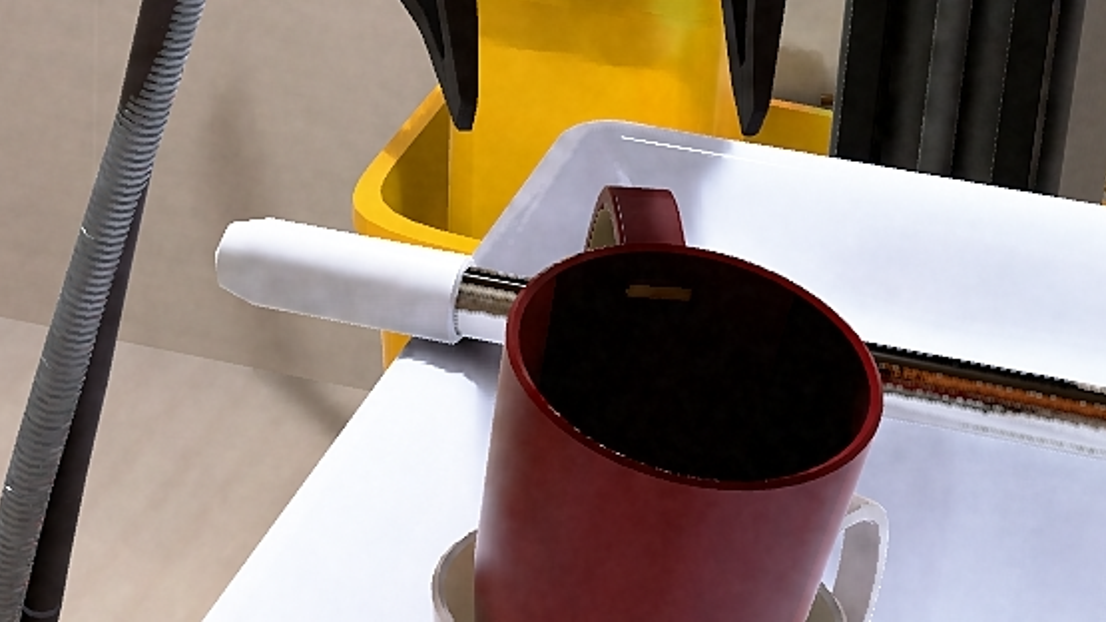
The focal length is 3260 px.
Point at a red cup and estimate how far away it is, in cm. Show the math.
Position in the image: (628, 507)
Endpoints: (496, 395), (870, 446)
Size in the image = sqrt((870 - 496)^2 + (446 - 395)^2) = 377 px
Physical size: about 7.1 cm
Depth = focal length * physical size / size in the image = 3260 * 7.1 / 377 = 61.4 cm
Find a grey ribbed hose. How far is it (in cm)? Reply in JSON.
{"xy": [18, 543], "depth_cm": 81.0}
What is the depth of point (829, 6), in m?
2.33
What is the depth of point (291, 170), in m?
2.50
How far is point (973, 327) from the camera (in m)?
0.98
